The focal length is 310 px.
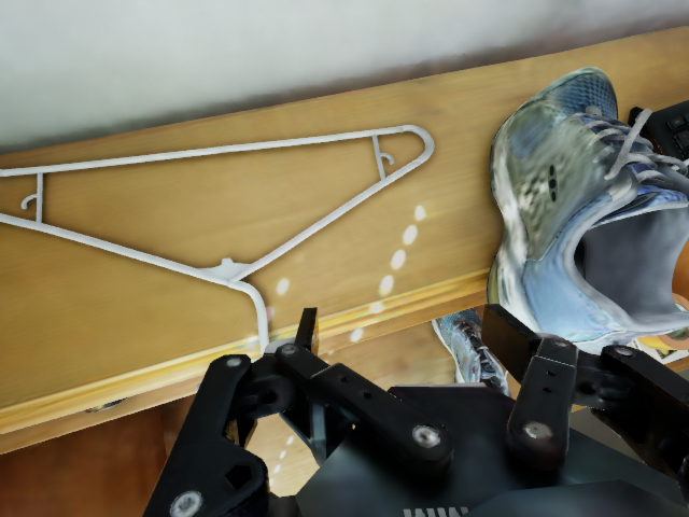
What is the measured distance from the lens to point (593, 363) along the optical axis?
0.364ft

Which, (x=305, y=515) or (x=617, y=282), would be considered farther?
(x=617, y=282)

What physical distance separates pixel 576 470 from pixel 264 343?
8.51 inches

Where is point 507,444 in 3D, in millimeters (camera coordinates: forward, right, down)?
(72, 39, 44)

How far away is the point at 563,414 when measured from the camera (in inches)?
2.95

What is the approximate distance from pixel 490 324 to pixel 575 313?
0.095 meters

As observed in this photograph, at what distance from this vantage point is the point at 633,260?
0.734ft

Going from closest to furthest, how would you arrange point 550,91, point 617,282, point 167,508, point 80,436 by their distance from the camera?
point 167,508 → point 617,282 → point 550,91 → point 80,436

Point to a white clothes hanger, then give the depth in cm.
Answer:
[233, 277], 25.8 cm

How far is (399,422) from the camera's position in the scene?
0.072m

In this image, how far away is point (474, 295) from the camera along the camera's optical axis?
329mm

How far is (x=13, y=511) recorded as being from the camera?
311 mm

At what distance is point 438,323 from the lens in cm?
65.7

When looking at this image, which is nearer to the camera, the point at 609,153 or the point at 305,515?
the point at 305,515

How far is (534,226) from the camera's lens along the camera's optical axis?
244 mm

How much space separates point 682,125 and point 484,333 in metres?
0.352

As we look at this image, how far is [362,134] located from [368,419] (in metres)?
0.276

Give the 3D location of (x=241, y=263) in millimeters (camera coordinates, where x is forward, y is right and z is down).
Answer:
(263, -88, 4)
